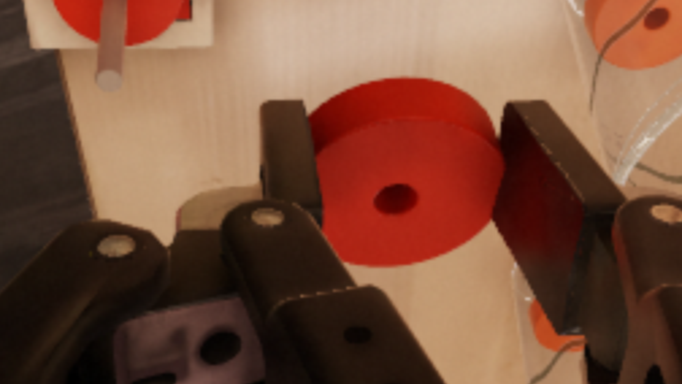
Weighing pixel (553, 304) against pixel (207, 6) for camera distance, the nearer is pixel (553, 304).
Pixel (207, 6) and pixel (634, 285) sit about 8.0 inches from each other.
Of the pair pixel (112, 58) and pixel (634, 285), the one farther out is pixel (112, 58).
From the viewpoint of this photo, pixel (496, 9) is 12.5 inches away.
Pixel (553, 304) and pixel (496, 9) are 7.5 inches apart.
In this image, the depth of pixel (558, 96) is roughly 13.6 inches.
